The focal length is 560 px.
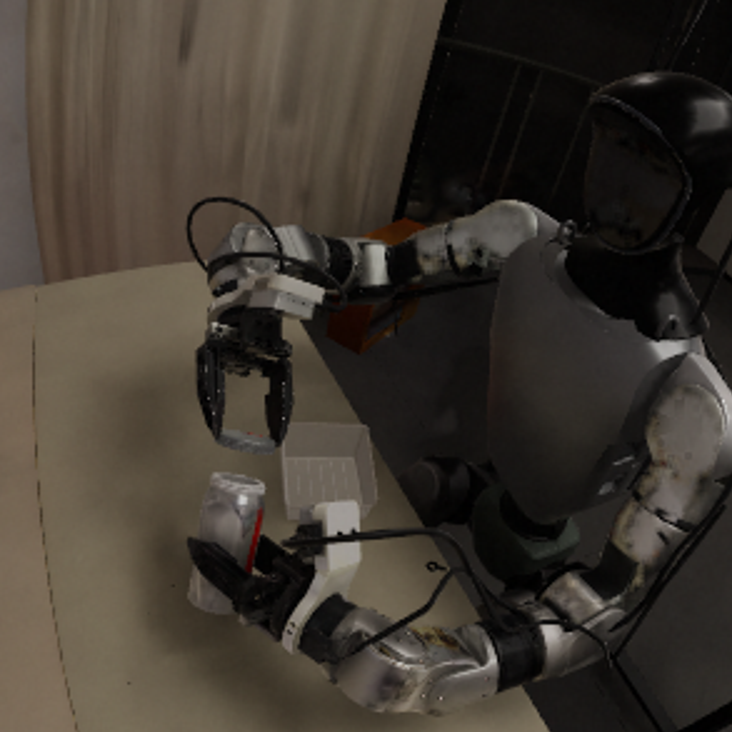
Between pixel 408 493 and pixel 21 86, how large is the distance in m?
1.723

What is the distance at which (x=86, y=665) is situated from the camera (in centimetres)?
40.1

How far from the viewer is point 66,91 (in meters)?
1.513

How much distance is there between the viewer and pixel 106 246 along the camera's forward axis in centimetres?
193.1

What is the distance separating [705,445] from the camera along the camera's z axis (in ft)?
1.167

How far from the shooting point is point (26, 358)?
0.691 meters

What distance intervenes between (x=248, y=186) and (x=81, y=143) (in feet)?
2.125

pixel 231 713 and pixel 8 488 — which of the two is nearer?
pixel 231 713

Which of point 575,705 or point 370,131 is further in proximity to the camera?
point 370,131

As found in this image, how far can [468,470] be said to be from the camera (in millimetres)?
798

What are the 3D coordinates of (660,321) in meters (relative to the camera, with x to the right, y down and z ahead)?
(0.238, -0.045, 0.418)

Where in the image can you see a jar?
[223, 518]

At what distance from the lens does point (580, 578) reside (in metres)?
0.421

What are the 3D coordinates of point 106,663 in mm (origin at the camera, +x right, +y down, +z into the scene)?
(-234, 248, 407)

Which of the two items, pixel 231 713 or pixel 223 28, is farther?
pixel 223 28

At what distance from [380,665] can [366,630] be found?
2.7 cm

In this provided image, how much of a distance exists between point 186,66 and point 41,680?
182.8cm

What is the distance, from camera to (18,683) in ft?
1.212
